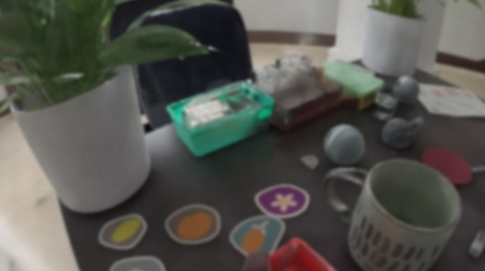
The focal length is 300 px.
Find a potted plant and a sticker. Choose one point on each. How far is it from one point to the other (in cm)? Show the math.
Potted plant: at (380, 48), depth ≈ 64.6 cm
Sticker: at (259, 241), depth ≈ 32.2 cm
Difference in the image plane ≈ 47.3 cm
Depth difference = 64.6 - 32.2 = 32.4 cm
Total distance = sqrt(difference in the image plane^2 + depth difference^2) = sqrt(47.3^2 + 32.4^2) = 57.3 cm
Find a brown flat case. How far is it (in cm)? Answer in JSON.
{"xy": [296, 111], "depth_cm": 47.4}
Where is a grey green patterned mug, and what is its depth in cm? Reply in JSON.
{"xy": [396, 232], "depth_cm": 23.1}
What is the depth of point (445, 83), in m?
0.684
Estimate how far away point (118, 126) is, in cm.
30.7
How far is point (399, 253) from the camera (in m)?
0.240
